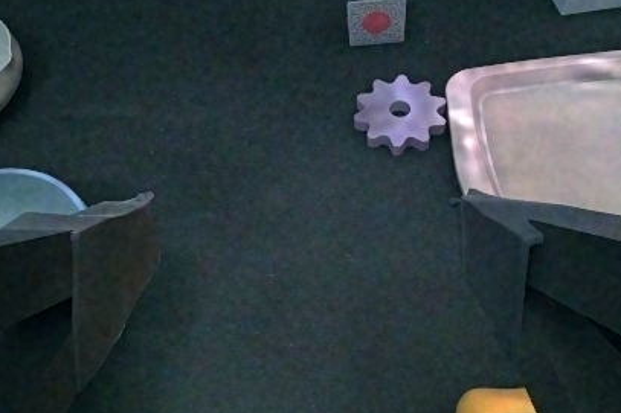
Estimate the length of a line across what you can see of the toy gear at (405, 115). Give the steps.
Physical size ≈ 5.0 cm
Edge pixels: (353, 115), (440, 115)
Apparent size = 440 - 353 = 87 px
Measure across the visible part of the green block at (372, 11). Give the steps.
Physical size ≈ 3.6 cm
Edge pixels: (348, 13), (405, 9)
Apparent size = √((405 - 348)² + (13 - 9)²) = 57 px
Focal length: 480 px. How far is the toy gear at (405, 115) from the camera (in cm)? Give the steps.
Depth = focal length × physical size / apparent size = 480 × 5.0 / 87 = 27.6 cm
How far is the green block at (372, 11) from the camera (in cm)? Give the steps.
Depth = focal length × physical size / apparent size = 480 × 3.6 / 57 = 30.3 cm
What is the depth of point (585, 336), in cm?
6.5
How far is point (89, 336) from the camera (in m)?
0.070
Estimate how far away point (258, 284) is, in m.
0.240
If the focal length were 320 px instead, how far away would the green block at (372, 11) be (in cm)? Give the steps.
Depth = focal length × physical size / apparent size = 320 × 3.6 / 57 = 20.2 cm
